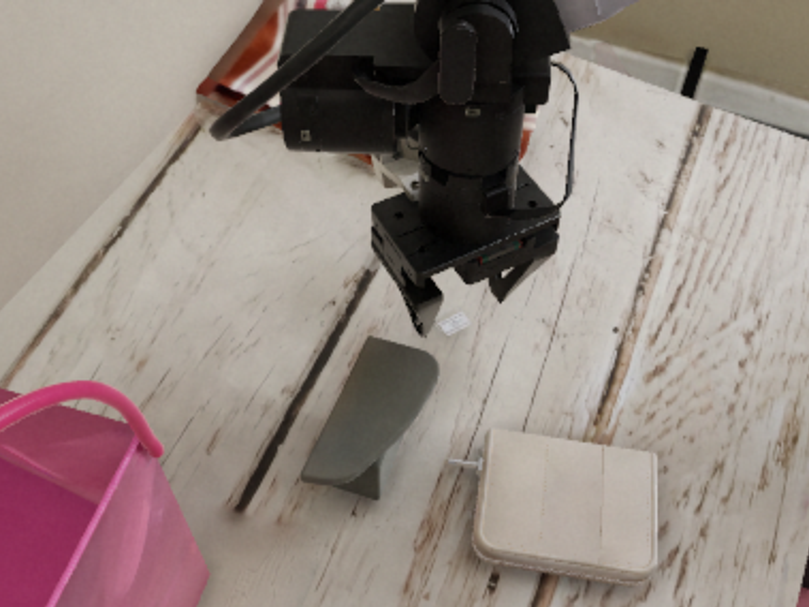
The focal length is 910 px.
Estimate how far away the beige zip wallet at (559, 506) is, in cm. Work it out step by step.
True size ≈ 11.3 cm
Endpoints: (478, 494), (657, 522)
Size in pixels = √((657 − 478)² + (522 − 494)²) = 181 px
Depth = focal length × true size / size in pixels = 910 × 11.3 / 181 = 56.8 cm
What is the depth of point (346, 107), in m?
0.46
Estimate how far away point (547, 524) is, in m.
0.56
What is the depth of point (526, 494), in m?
0.58
